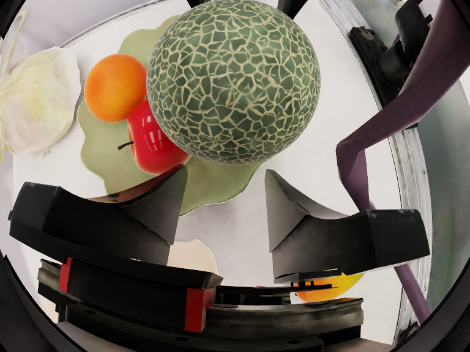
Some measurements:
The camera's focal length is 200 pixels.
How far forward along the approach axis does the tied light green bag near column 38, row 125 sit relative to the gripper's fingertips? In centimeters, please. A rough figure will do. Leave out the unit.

5

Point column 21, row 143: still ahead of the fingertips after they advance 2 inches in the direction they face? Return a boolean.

False

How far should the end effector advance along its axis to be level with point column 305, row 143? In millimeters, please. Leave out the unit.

80

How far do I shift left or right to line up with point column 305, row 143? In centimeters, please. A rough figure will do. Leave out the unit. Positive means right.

9

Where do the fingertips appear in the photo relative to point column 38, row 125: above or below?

Below

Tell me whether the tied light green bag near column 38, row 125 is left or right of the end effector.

left

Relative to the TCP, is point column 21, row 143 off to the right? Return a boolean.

False

